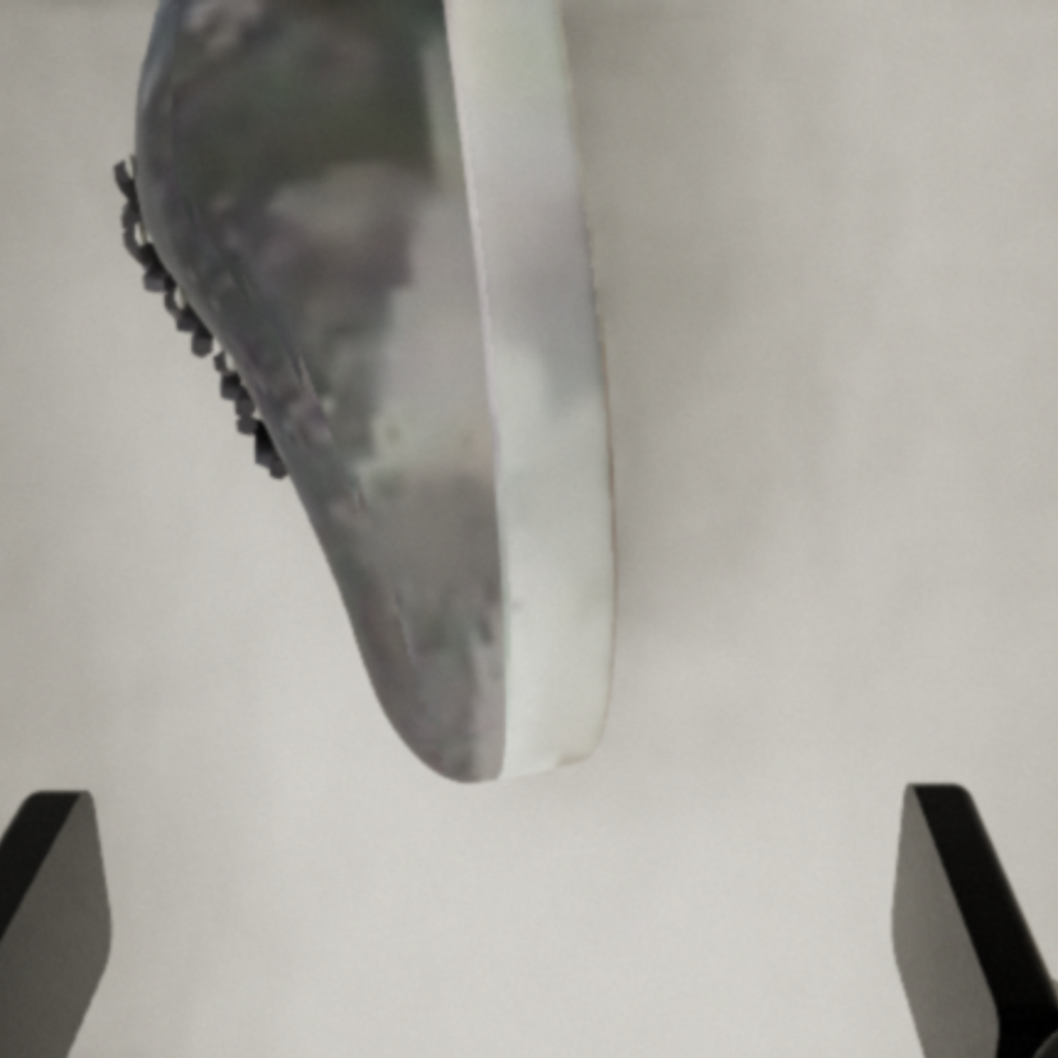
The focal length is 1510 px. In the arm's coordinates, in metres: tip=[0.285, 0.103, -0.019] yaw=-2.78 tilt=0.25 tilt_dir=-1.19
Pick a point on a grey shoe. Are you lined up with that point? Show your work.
Grey shoe: at (406, 411)
Spot straight below the gripper: (525, 663)
Error right in the image ≈ -0.017 m
Error up in the image ≈ 0.041 m
Image right, in the arm's axes = (cos(yaw), sin(yaw)) = (cos(-2.78), sin(-2.78)) = (-0.935, -0.354)
Image up, in the arm's axes = (-sin(yaw), cos(yaw)) = (0.354, -0.935)
Move = error right × image right + error up × image up = -0.017 × (-0.935, -0.354) + 0.041 × (0.354, -0.935) = (0.030, -0.032) m
New position = tip + move = (0.285, 0.103) + (0.030, -0.032) = (0.315, 0.071) m
Distance to move = √(0.030² + (-0.032)²) = 0.044 m
Lined up (within 0.02 m)? 0.044 ≥ 0.02, so no
